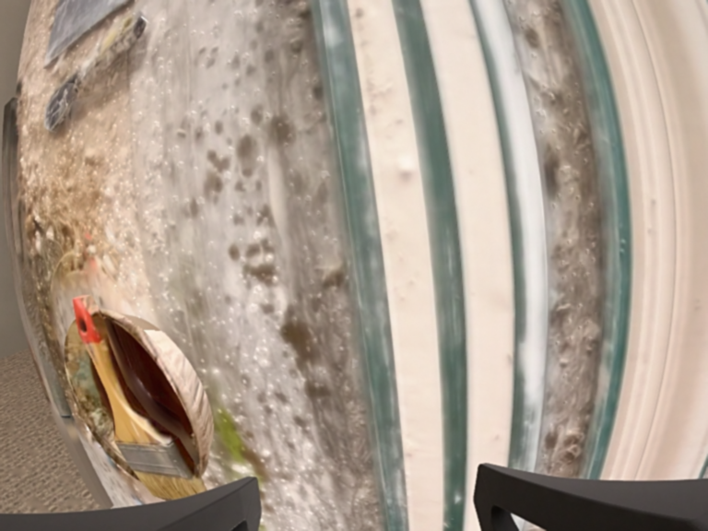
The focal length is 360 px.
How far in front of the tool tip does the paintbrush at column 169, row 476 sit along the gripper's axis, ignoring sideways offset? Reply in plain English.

166 millimeters more.

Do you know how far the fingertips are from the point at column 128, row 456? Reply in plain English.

About 312 millimeters from the point at column 128, row 456.

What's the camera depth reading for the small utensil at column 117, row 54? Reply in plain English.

It's roughly 254 millimeters from the lens.

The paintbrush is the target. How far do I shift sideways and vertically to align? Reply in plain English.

Just 170 millimeters to the left and 121 millimeters down.

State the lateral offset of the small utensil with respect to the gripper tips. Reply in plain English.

Approximately 236 millimeters to the left.

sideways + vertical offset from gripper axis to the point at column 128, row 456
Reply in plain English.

To center the point at column 128, row 456 on the tool axis, the gripper moves 225 millimeters to the left and 120 millimeters down.

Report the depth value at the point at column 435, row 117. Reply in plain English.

I'd estimate 200 millimeters.

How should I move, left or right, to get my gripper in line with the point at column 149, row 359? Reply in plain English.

The answer is left.

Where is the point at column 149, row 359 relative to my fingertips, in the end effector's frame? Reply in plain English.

In gripper coordinates, the offset from the fingertips to the point at column 149, row 359 is 191 millimeters to the left, 18 millimeters down and 196 millimeters forward.

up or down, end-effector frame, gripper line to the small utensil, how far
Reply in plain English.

That's 275 millimeters up, gripper frame.

